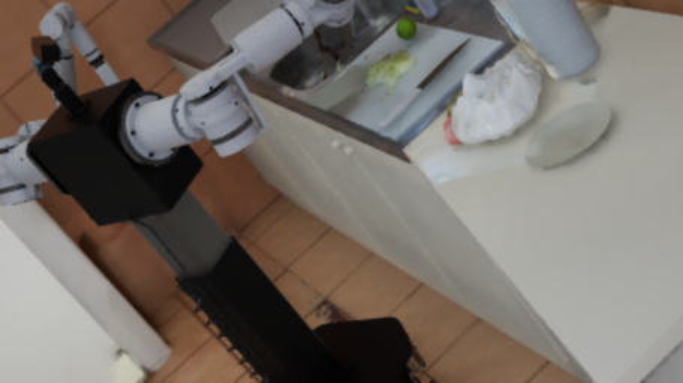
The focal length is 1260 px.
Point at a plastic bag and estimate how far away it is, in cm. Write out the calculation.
Pixel: (498, 95)
Edge pixels: (443, 124), (540, 79)
Apparent size = √((540 − 443)² + (124 − 79)²) = 107 px
Actual size ≈ 22.9 cm
Depth = focal length × actual size / apparent size = 1260 × 22.9 / 107 = 269.7 cm
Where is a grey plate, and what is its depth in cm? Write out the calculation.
Pixel: (556, 132)
Edge pixels: (527, 161), (609, 106)
Apparent size = √((609 − 527)² + (161 − 106)²) = 99 px
Actual size ≈ 18.8 cm
Depth = focal length × actual size / apparent size = 1260 × 18.8 / 99 = 239.3 cm
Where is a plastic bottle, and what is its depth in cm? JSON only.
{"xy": [432, 5], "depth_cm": 331.5}
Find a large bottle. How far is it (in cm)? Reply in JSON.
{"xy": [565, 24], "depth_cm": 253.8}
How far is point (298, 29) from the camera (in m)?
2.731
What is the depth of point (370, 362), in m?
3.362
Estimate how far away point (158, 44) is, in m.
4.576
